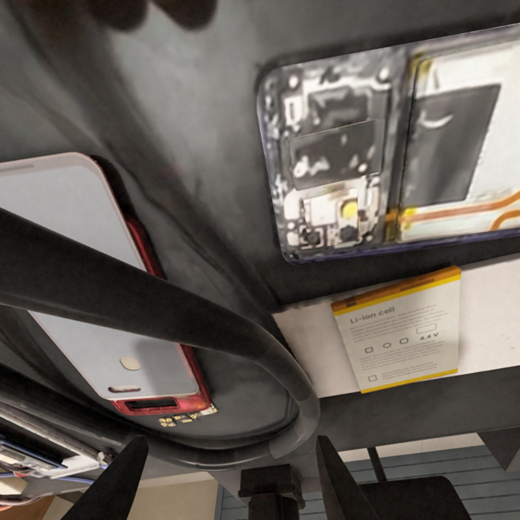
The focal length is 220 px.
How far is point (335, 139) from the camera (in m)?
0.08
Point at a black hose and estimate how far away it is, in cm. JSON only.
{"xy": [64, 266], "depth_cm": 4.1}
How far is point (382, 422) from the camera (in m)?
0.20
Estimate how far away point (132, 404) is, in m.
0.18
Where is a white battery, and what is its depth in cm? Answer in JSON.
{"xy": [404, 333], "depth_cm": 12.6}
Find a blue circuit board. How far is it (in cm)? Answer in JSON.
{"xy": [28, 462], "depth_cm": 20.5}
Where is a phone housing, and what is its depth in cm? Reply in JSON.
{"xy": [385, 170], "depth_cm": 8.7}
